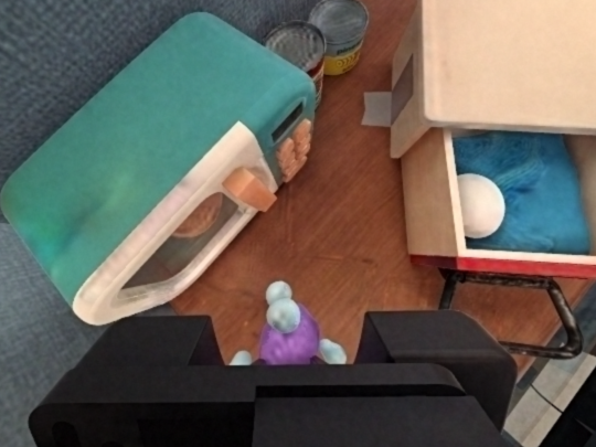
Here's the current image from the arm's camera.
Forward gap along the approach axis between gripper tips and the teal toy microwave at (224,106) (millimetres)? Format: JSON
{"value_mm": 50}

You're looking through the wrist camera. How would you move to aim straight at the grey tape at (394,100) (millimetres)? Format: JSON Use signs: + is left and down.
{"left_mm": -125, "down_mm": -151}

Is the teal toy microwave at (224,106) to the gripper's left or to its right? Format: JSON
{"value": "left"}

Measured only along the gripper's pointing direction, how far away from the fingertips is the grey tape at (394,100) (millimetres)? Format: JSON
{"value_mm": 193}

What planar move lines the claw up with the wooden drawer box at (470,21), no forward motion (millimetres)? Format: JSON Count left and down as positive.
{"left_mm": -146, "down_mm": -205}

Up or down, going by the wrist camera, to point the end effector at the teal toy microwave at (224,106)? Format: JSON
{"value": "up"}

